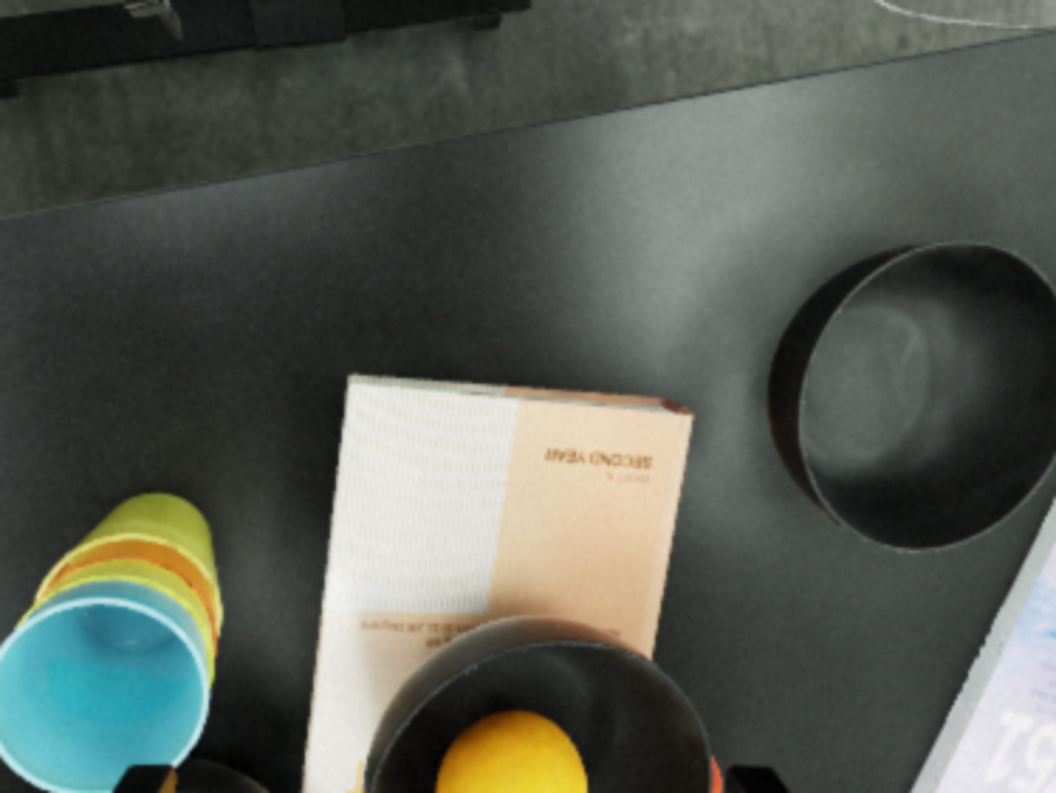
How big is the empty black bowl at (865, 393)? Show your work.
Actual size ≈ 17.5 cm
Edges: (813, 504), (1044, 273)
Apparent size = sqrt((1044 - 813)^2 + (504 - 273)^2) = 327 px
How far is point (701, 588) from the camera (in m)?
0.497
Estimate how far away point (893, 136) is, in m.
0.473
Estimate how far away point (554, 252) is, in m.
0.447
